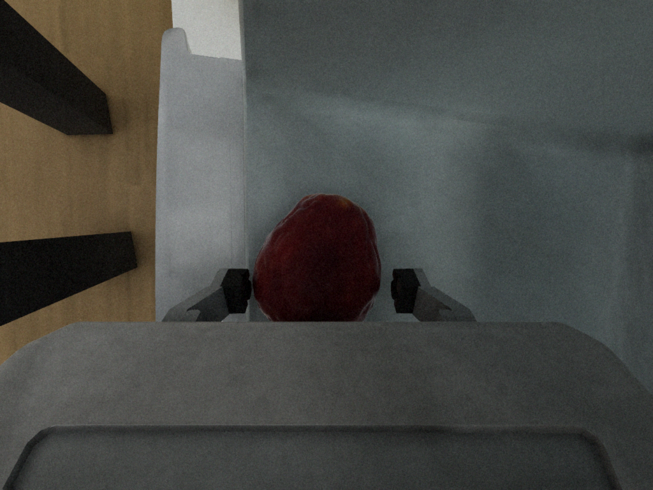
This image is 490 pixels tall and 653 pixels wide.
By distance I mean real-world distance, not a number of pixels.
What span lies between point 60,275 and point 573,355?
2.926 ft

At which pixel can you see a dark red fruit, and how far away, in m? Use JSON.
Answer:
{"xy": [331, 229], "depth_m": 0.139}

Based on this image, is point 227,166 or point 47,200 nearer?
point 227,166

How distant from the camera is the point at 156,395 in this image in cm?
8.3

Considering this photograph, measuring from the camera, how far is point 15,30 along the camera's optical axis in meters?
0.631

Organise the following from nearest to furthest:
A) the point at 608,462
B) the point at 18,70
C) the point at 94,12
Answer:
1. the point at 608,462
2. the point at 18,70
3. the point at 94,12

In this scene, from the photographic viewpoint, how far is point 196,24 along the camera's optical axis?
18.32 inches

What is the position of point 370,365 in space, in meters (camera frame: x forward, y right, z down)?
(0.092, 0.014, 0.038)

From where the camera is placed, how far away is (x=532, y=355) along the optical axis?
0.095 meters

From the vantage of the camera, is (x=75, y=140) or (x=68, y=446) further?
(x=75, y=140)

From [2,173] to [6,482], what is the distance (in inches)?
55.98

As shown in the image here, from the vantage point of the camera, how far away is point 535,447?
74mm

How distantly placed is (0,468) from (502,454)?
4.72 inches

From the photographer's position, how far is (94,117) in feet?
3.085

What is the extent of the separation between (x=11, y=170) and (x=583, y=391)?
1505 millimetres

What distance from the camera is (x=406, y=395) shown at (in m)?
0.083

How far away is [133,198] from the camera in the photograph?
3.634 ft

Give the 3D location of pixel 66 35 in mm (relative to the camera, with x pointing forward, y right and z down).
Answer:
(1015, -903, -728)
